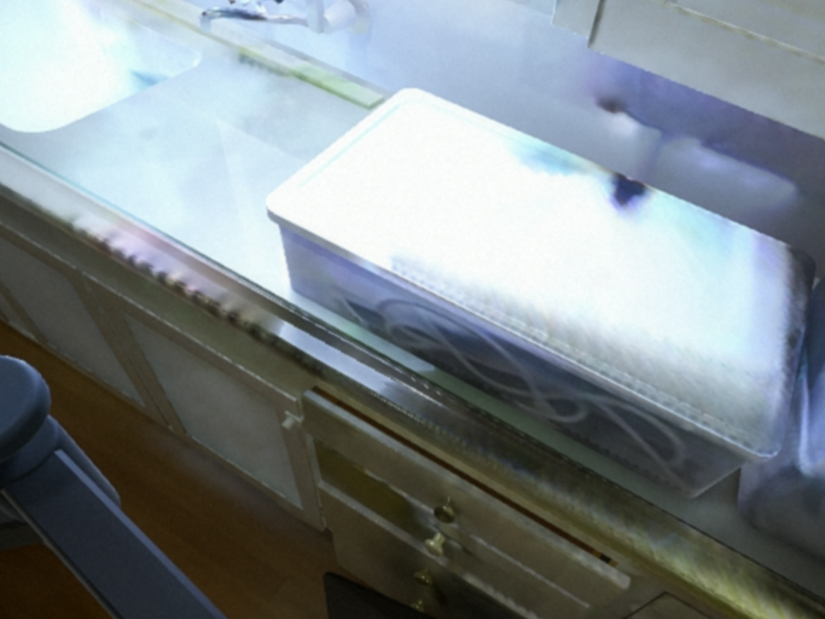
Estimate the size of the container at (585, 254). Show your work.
Actual size ≈ 57.7 cm
Edge pixels: (341, 137), (797, 367)
Size in pixels = √((797 - 341)² + (367 - 137)²) = 511 px
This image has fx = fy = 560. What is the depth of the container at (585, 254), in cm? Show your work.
Distance from the camera = focal length · actual size / size in pixels = 560 · 57.7 / 511 = 63.2 cm
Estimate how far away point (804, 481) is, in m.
0.51
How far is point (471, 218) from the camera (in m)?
0.64
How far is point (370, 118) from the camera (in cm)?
71.9
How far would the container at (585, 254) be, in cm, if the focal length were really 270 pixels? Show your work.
Distance from the camera = focal length · actual size / size in pixels = 270 · 57.7 / 511 = 30.5 cm
